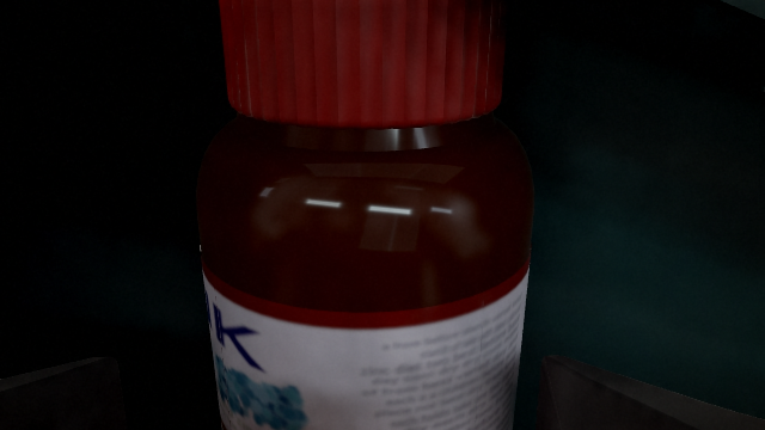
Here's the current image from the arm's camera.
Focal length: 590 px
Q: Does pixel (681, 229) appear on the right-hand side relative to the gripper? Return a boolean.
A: true
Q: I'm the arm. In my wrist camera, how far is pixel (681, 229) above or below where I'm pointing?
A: 1.6 cm up
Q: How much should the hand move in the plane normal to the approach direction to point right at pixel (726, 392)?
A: 7.7 cm to the right, 2.0 cm down
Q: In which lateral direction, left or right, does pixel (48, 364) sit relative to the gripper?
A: left
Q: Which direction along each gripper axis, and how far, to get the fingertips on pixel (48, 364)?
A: 6.0 cm to the left, 1.4 cm down, 3.2 cm forward
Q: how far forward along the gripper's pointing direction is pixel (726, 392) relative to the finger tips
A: 3.1 cm
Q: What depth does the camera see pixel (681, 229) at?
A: 10.7 cm
